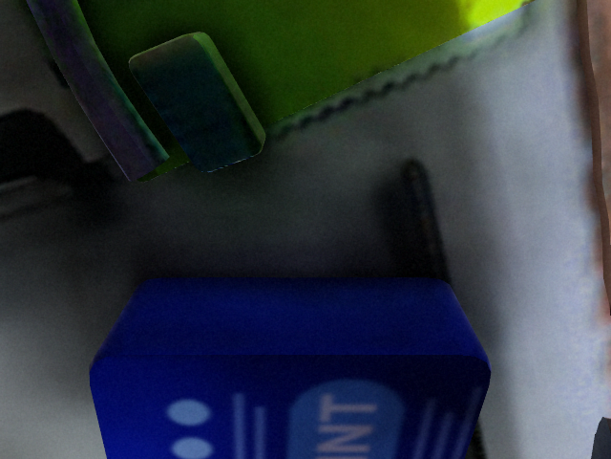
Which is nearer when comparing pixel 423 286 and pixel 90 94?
pixel 90 94

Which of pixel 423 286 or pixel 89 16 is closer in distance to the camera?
pixel 89 16

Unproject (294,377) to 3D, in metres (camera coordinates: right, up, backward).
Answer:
(-0.002, -0.025, -0.076)

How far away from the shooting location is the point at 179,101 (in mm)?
67

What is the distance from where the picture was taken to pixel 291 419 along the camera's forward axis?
80mm

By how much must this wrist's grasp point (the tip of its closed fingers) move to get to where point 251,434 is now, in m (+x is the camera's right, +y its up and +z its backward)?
(-0.005, -0.004, -0.004)

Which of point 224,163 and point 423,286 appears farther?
point 423,286

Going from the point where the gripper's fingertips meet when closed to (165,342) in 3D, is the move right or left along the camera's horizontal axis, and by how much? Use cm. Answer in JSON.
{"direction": "left", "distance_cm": 1.8}

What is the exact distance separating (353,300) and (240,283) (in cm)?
2.4

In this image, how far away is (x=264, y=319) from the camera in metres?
0.082

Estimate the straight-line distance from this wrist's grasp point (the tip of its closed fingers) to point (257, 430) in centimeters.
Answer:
0.5

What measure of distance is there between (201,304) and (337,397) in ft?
0.100

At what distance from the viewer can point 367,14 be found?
72mm

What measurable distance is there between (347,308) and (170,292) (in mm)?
35

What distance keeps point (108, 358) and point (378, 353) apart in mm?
45

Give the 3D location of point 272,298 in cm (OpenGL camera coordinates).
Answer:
(-0.6, -1.4, -8.8)

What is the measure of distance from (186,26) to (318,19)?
21mm

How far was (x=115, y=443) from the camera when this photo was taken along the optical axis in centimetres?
8.3

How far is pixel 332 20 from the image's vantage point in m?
0.072

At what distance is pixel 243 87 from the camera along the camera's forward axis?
7.7 cm

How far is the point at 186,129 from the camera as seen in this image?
0.069 meters

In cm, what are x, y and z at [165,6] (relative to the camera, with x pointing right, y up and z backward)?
(-2.2, 3.5, -7.1)

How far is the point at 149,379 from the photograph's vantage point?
0.076 m
